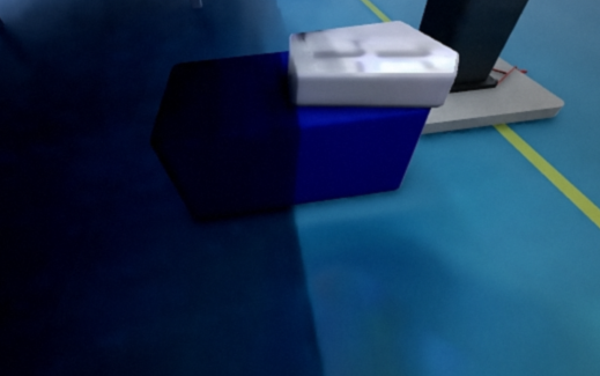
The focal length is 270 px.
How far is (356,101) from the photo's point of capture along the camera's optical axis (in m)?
0.422

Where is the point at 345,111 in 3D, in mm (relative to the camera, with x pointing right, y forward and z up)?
(69, 428, 119)

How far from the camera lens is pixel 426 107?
16.66 inches

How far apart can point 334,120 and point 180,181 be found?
0.269 m

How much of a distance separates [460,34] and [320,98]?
1.492ft

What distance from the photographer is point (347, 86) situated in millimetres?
404

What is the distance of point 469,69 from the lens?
2.350ft

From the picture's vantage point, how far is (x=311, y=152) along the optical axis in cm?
44.9

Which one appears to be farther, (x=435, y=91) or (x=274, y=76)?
(x=274, y=76)

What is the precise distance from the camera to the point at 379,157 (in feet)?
1.596

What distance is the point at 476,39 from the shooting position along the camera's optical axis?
65.9 centimetres

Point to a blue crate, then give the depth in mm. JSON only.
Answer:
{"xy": [212, 159], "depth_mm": 424}

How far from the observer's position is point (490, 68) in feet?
2.378

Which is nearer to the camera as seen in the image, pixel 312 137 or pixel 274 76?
pixel 312 137

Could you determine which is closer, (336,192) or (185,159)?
(185,159)

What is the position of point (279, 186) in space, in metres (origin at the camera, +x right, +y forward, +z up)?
(-0.040, 0.499, 0.002)

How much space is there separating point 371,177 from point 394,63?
0.658 feet

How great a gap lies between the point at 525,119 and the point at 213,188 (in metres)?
0.767
